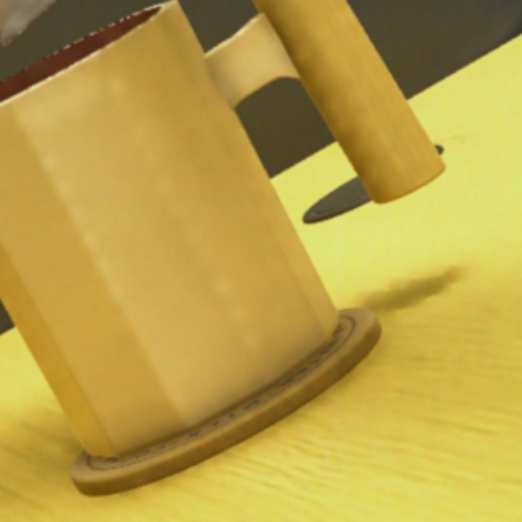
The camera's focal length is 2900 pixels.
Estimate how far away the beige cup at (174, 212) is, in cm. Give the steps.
Physical span ≈ 12.5 cm
Endpoints: (5, 308), (398, 88)
Span in pixels = √((398 − 5)² + (308 − 88)²) = 450 px
Depth = focal length × physical span / span in pixels = 2900 × 12.5 / 450 = 80.6 cm
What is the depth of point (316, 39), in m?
0.807
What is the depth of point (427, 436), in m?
0.682
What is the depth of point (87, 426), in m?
0.806
